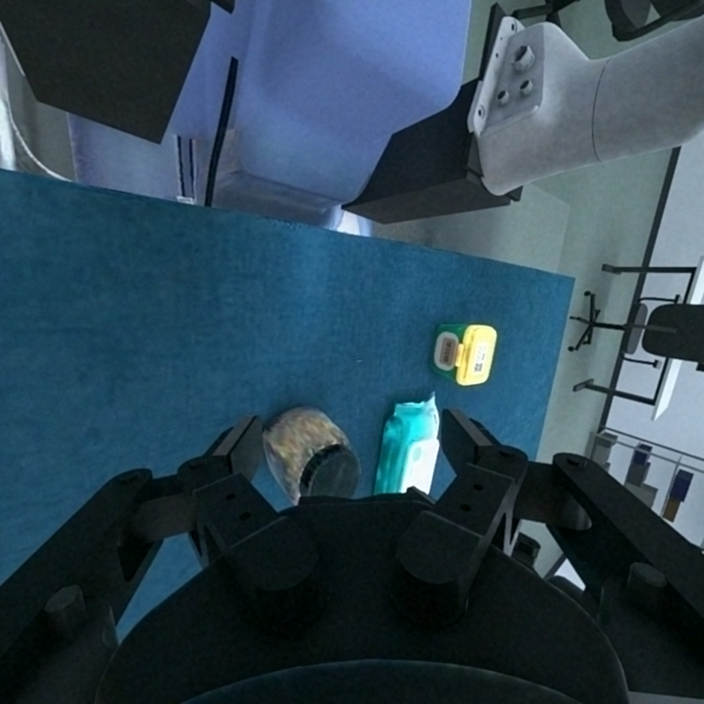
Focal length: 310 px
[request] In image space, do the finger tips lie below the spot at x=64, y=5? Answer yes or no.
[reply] Yes.
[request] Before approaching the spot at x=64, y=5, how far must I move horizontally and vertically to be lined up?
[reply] 23.0 cm to the left; 29.0 cm up.
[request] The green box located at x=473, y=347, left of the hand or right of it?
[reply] Right.
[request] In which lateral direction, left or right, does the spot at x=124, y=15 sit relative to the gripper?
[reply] Left.
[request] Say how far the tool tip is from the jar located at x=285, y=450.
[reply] Around 17.3 cm.
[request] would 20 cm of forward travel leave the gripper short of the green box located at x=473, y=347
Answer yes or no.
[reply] Yes.
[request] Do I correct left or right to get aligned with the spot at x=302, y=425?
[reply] Left.
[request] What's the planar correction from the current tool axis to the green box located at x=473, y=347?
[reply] 18.1 cm to the right; 1.9 cm down.
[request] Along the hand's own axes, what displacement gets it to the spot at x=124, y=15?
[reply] 18.3 cm to the left; 28.4 cm up; 16.4 cm forward.
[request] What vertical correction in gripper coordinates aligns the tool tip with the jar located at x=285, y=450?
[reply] 9.0 cm down.
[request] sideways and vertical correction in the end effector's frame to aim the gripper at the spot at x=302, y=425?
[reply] 5.1 cm to the left; 7.8 cm down.
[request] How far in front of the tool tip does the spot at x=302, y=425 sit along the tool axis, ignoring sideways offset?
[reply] Around 16.3 cm.
